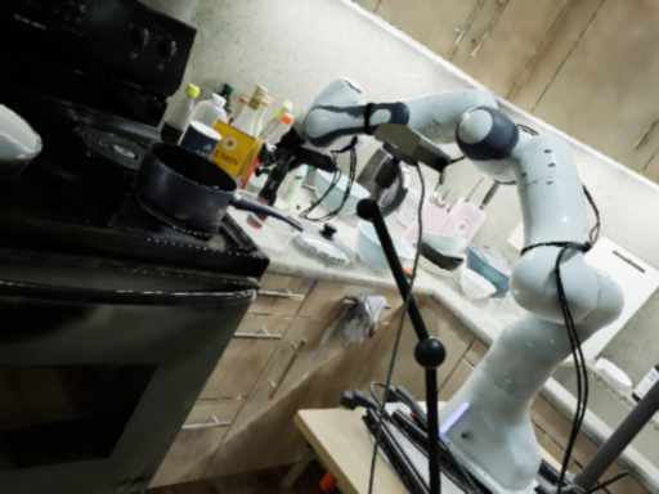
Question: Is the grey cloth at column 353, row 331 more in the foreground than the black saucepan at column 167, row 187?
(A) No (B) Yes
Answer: A

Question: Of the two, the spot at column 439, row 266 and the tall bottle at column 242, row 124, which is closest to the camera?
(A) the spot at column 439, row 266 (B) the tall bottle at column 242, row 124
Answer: B

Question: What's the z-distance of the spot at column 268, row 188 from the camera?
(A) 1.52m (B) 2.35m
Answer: A

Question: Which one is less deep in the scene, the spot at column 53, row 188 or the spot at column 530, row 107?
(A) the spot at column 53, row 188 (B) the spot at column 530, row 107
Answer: A

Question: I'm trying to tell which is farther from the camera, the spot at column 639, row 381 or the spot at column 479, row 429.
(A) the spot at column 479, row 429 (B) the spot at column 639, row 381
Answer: B

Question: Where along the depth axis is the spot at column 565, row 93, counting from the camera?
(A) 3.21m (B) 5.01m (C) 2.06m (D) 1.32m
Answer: C

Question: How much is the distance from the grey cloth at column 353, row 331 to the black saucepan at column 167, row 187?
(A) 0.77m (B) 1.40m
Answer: A

